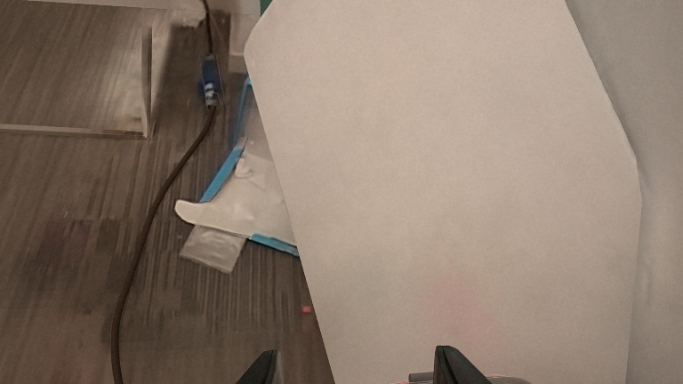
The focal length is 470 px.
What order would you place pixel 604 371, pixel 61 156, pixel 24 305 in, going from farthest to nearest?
pixel 61 156, pixel 24 305, pixel 604 371

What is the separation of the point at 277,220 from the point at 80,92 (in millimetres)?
723

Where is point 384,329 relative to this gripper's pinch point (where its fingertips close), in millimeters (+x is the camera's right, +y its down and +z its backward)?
(76, 214, -759)

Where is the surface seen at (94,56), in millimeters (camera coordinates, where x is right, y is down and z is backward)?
(-771, -423, -1460)

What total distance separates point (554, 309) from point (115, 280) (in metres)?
0.892

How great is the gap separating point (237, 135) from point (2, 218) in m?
0.598

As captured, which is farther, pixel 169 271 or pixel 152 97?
pixel 152 97

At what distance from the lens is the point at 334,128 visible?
94.7cm

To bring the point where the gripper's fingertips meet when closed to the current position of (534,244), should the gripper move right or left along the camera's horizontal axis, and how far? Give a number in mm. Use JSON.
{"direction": "right", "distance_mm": 264}

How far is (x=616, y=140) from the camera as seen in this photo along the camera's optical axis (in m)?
0.569

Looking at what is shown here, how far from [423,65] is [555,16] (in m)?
0.218

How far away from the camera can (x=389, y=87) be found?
33.00 inches

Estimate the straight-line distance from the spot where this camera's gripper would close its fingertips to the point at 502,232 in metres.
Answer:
0.631

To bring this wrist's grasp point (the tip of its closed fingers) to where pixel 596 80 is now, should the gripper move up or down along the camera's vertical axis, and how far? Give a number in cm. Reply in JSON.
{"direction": "up", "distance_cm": 17.7}

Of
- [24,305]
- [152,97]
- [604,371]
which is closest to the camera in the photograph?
[604,371]

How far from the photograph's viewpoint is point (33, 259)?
1.046 meters

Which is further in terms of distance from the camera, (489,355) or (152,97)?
(152,97)

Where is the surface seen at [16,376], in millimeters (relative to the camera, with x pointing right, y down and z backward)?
(-627, 356, -903)

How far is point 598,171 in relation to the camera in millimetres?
584

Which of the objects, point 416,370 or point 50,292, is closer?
point 416,370

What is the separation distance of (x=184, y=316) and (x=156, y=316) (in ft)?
0.195

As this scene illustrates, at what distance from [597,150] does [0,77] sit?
1.546 metres

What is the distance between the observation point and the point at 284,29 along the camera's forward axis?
3.514ft

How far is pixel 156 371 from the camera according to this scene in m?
0.940

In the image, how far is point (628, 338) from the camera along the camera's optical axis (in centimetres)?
56.2

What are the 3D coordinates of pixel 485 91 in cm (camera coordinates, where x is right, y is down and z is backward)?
(21.4, -15.1, -69.8)

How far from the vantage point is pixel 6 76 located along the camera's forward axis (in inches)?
53.71
